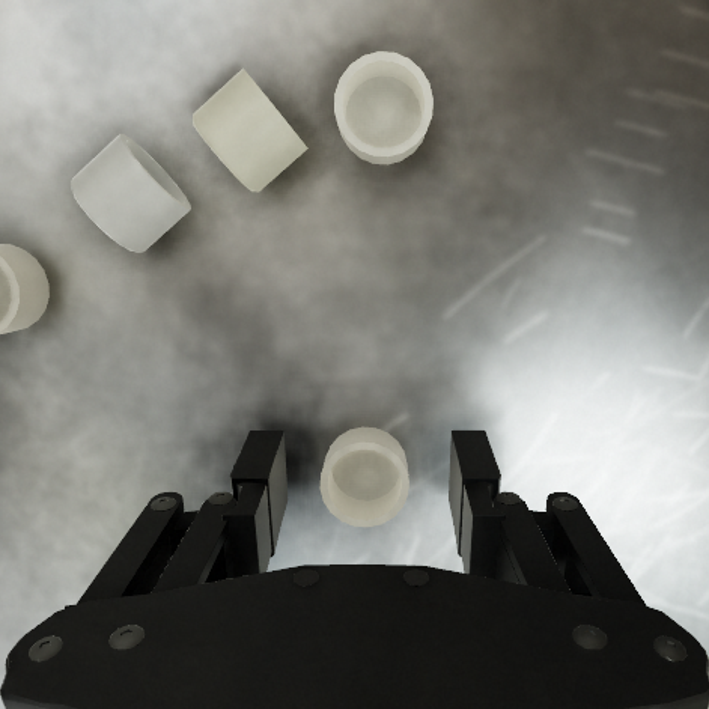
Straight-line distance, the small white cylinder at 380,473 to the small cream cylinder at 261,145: 7 centimeters.
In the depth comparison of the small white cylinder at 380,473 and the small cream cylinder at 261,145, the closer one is the small cream cylinder.
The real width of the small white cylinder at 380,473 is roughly 2 centimeters.
